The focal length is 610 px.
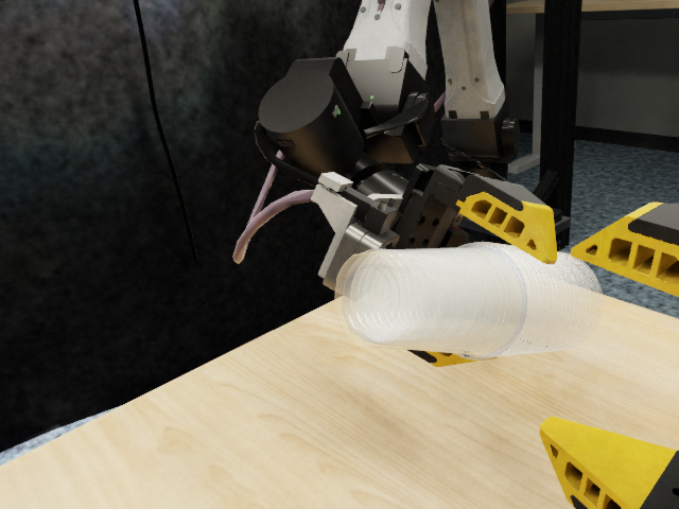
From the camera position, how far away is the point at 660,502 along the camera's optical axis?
0.270m

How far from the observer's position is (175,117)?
135.8 cm

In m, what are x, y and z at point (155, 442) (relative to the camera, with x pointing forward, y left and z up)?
(0.485, 0.146, -0.150)

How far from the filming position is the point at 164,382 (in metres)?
1.570

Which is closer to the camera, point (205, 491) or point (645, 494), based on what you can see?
point (645, 494)

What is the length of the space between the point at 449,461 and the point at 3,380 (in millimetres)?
1272

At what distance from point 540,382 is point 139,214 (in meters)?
1.114

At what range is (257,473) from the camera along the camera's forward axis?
1.452ft

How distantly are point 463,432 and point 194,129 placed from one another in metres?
1.106

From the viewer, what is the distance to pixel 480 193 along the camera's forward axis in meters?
0.374

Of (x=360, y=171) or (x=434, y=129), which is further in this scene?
(x=434, y=129)

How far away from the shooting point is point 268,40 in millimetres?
1442

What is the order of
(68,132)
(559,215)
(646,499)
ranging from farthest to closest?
(68,132) > (559,215) > (646,499)

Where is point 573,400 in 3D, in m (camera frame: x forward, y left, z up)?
(0.477, -0.183, -0.114)

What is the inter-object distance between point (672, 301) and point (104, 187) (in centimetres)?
151.7

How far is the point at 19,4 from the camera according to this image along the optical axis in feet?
3.813

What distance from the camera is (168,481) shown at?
1.458ft

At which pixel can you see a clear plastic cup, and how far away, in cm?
(363,301), 30.3 cm
